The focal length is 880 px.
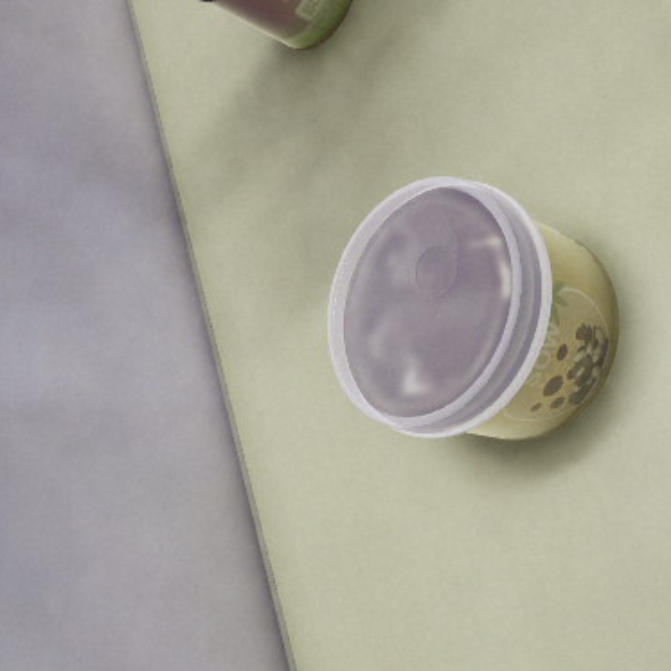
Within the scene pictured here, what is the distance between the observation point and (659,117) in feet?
0.95

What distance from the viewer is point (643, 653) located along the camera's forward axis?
26.2 cm

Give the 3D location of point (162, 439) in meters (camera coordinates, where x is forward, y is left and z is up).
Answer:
(0.395, 0.076, -0.046)

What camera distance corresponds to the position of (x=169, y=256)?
47.0 cm

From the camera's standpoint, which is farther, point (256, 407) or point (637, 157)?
point (256, 407)

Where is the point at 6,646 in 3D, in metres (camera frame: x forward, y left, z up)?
(0.301, 0.110, -0.104)

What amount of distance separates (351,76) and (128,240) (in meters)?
0.14

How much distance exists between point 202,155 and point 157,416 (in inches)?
6.38

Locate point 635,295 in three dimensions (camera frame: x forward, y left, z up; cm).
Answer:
(28.4, -9.8, 1.3)

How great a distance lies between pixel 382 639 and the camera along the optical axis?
0.34 meters

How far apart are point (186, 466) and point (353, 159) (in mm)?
156

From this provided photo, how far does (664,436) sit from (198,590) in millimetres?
196

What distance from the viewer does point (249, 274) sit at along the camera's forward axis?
0.44 metres

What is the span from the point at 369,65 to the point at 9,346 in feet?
0.65

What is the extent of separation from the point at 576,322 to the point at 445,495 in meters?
0.09

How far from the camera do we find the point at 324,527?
1.208 feet

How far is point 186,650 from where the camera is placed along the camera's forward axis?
0.34 metres

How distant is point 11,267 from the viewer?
39.5 centimetres

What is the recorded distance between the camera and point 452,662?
311 mm
